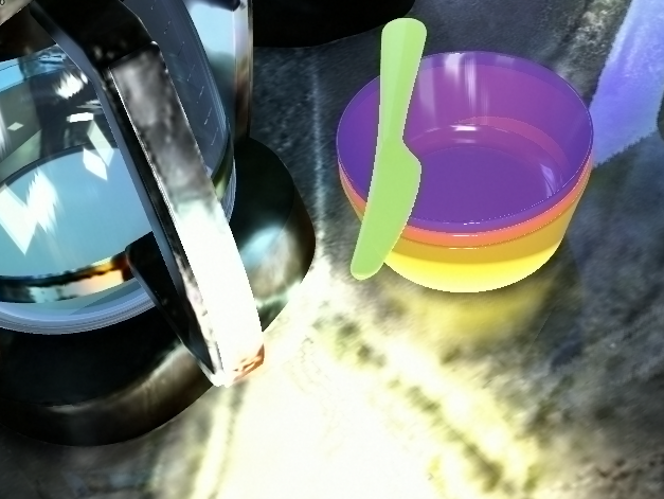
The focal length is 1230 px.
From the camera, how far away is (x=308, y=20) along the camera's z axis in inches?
28.87

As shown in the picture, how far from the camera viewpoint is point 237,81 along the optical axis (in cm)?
59.8

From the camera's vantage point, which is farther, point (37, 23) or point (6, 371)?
point (6, 371)

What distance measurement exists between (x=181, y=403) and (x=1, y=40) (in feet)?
0.633

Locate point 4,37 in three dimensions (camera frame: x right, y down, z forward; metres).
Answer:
(-0.119, -0.077, 0.446)

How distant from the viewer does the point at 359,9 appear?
74.4 cm

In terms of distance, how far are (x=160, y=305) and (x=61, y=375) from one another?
6.9 cm

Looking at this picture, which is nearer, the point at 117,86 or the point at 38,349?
the point at 117,86

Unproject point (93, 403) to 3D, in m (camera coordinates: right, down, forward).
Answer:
(-0.105, 0.068, 0.542)

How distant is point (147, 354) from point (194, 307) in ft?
0.300

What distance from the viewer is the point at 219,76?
60.0 cm

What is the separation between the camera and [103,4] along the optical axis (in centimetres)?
42.3

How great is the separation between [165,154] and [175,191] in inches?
0.58

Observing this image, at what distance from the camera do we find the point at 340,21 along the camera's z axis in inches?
29.14

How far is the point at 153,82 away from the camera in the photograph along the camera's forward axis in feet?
1.378

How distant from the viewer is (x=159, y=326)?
0.564m

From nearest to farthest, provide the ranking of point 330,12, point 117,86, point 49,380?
1. point 117,86
2. point 49,380
3. point 330,12
